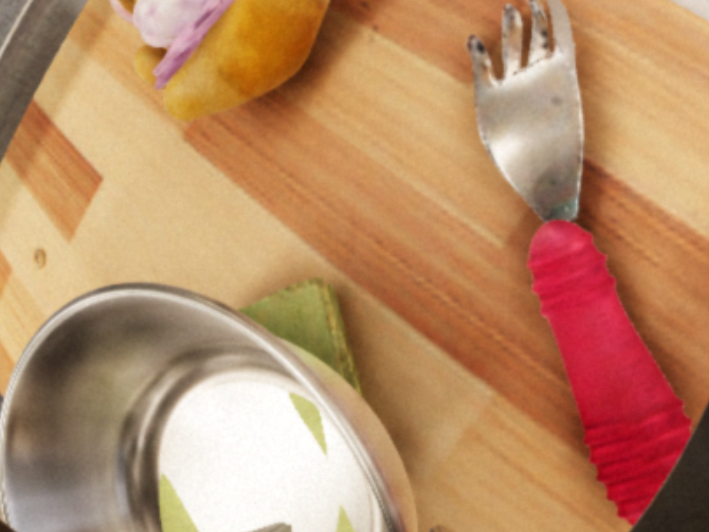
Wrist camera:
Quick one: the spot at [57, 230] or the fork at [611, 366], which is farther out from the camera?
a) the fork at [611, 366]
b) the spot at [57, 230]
b)
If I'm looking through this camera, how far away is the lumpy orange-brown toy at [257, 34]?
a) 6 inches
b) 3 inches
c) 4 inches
a)
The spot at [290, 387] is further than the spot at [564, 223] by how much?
1 inch.
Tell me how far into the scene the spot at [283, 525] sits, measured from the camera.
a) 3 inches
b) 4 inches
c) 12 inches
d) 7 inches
b)
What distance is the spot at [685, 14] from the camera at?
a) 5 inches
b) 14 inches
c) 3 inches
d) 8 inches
a)
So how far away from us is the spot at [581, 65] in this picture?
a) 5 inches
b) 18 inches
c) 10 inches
a)
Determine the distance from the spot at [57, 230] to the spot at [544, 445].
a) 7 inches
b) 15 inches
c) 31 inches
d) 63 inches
a)
